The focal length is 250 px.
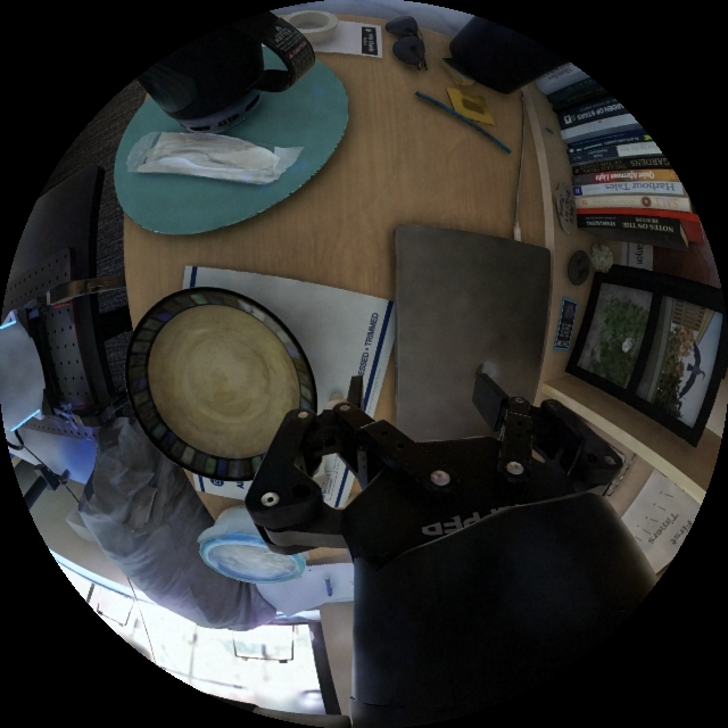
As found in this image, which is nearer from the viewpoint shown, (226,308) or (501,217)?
(226,308)

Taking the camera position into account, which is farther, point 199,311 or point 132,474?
point 132,474

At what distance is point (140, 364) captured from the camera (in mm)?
179

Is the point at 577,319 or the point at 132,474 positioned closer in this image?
the point at 132,474

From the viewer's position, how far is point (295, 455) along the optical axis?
0.082 m

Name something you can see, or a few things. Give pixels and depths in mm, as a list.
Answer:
- bowl (206, 340): 224 mm
- teal plate (178, 197): 169 mm
- flat grey stone (578, 258): 273 mm
- black mug (236, 110): 126 mm
- wrapped white napkin (179, 157): 144 mm
- dark book (576, 172): 223 mm

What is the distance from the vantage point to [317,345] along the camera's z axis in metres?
0.262

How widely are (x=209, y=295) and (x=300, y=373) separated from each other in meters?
0.105

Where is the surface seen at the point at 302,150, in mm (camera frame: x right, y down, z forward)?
(-61, -211, 182)

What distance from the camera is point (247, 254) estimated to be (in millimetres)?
217

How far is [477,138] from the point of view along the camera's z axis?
8.35 inches

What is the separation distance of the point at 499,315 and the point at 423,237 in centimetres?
14.1

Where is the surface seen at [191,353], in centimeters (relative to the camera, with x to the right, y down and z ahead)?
(-18.2, -1.1, 22.4)

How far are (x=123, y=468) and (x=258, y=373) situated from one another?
9.72 inches

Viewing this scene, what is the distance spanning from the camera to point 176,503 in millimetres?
286

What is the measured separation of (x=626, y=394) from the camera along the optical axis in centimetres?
22.6

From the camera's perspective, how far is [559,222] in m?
0.255

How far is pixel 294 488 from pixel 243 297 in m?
0.155
